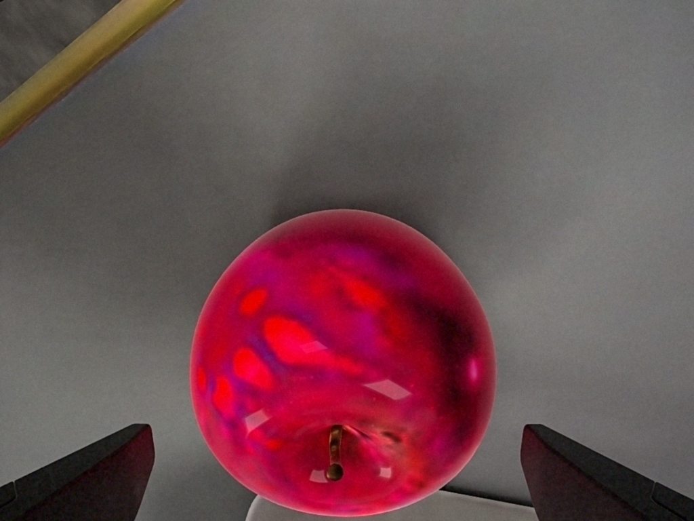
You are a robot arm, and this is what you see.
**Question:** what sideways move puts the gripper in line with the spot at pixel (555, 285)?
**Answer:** right 7.1 cm

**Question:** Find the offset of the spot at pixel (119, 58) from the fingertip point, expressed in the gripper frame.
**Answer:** left 5.7 cm, up 8.0 cm and forward 5.2 cm

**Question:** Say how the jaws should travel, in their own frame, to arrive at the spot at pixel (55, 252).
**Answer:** left 9.3 cm, up 1.9 cm and forward 6.9 cm

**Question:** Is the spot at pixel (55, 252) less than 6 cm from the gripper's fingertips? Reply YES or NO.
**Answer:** NO

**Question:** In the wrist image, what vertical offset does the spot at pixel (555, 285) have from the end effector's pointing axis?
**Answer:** up 0.9 cm

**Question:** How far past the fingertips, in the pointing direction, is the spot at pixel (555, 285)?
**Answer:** 6.6 cm

